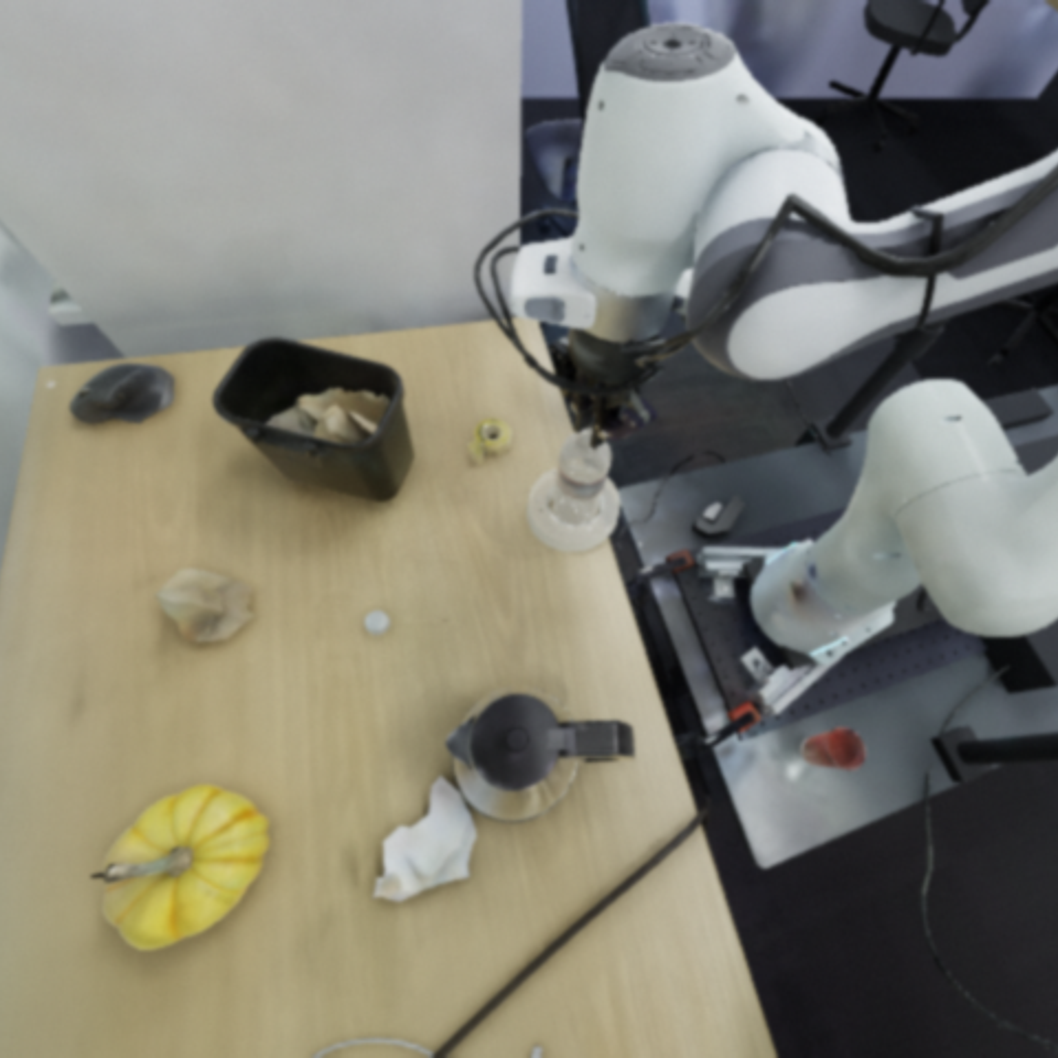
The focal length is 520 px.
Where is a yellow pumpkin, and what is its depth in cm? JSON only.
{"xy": [201, 884], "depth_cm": 47.8}
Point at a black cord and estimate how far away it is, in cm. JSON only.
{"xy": [530, 970], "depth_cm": 52.0}
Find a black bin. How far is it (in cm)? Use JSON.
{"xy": [349, 468], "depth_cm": 63.5}
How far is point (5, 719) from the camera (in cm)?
56.6
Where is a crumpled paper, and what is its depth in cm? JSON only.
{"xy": [223, 611], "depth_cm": 62.8}
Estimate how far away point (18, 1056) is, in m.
0.460
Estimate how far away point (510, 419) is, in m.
0.828
